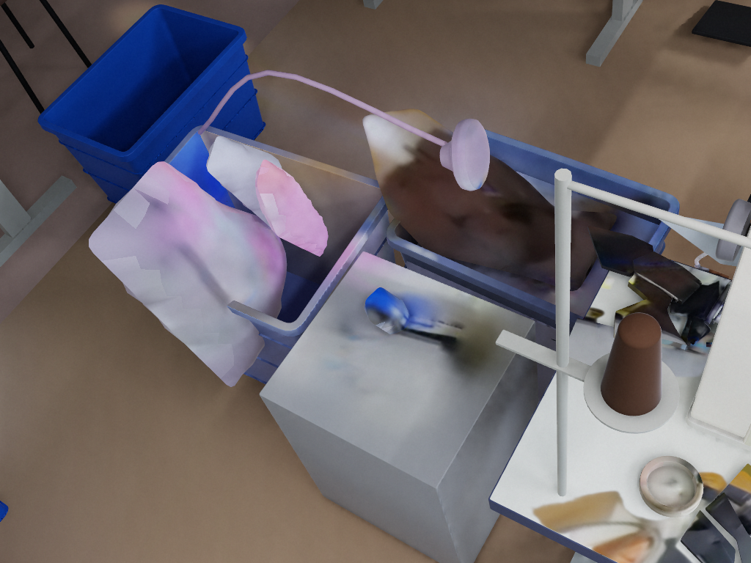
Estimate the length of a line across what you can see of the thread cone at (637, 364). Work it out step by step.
Real size: about 5.5 cm
Opposite edges: (606, 364), (662, 364)
Size in pixels = 662 - 606 = 56 px
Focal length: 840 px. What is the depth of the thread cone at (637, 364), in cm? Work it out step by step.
Depth = focal length * real size / size in pixels = 840 * 5.5 / 56 = 82.5 cm
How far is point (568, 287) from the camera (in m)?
0.818
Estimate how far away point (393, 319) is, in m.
1.665
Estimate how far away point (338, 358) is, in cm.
167.9
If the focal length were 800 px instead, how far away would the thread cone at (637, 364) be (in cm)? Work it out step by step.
Depth = focal length * real size / size in pixels = 800 * 5.5 / 56 = 78.6 cm
